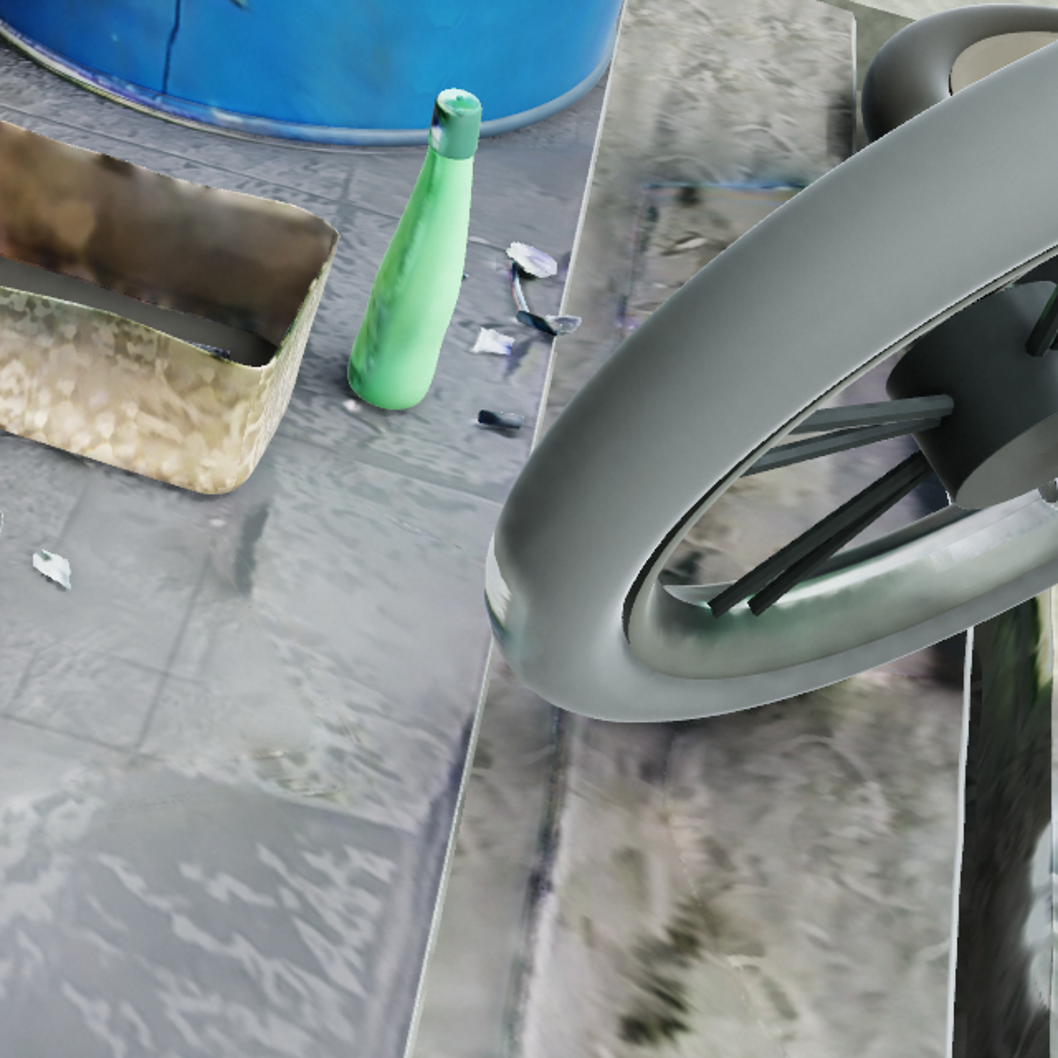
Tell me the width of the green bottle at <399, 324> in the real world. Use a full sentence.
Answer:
Width-wise, the green bottle at <399, 324> comes in at 0.053m.
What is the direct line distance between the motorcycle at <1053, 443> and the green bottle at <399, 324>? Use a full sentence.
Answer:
The direct distance between the motorcycle at <1053, 443> and the green bottle at <399, 324> works out to 0.434m.
